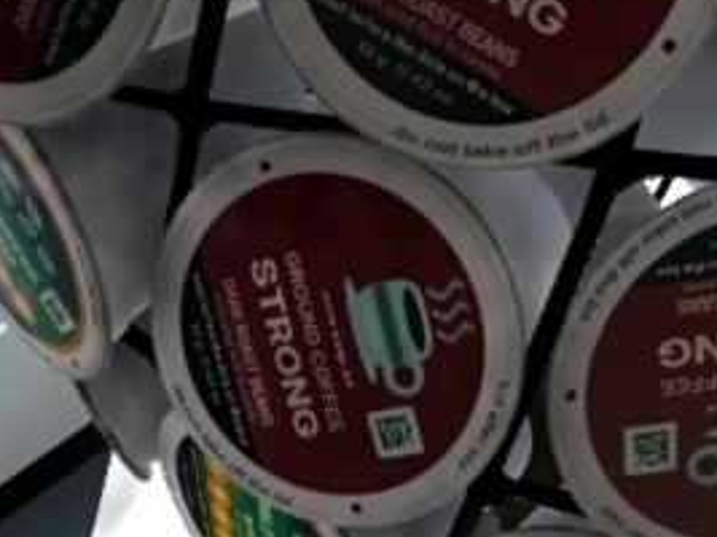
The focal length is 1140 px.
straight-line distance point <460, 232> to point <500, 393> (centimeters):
1.9
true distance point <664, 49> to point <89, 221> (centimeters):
7.2
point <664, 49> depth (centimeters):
11.6
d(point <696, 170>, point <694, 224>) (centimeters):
0.7
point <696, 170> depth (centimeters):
13.4
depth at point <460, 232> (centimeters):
12.4
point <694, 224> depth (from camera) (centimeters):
13.1
